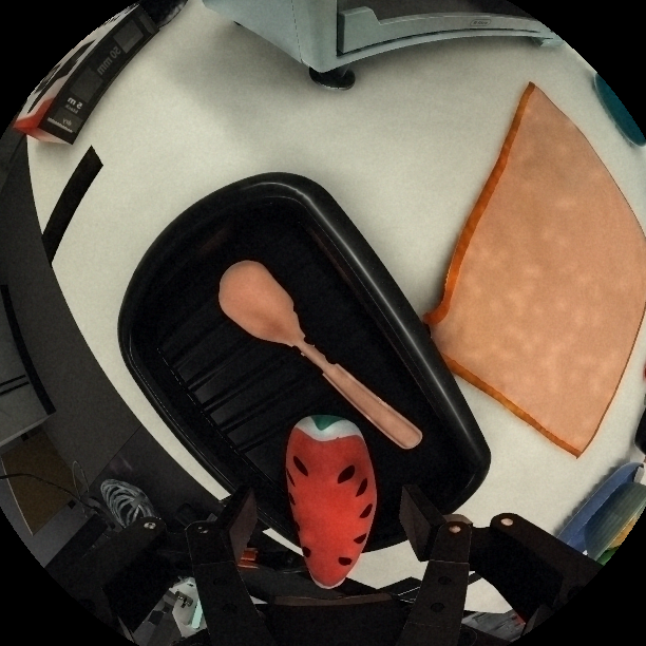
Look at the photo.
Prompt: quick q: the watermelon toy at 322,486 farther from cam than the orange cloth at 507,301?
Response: no

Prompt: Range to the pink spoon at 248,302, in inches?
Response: Estimated at 5.1 inches.

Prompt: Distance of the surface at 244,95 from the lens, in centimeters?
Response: Somewhere near 12.3 centimeters.

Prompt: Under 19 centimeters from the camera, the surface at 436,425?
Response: yes

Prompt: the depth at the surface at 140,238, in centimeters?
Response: I'd say 14.0 centimeters.

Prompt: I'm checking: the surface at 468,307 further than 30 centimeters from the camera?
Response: no

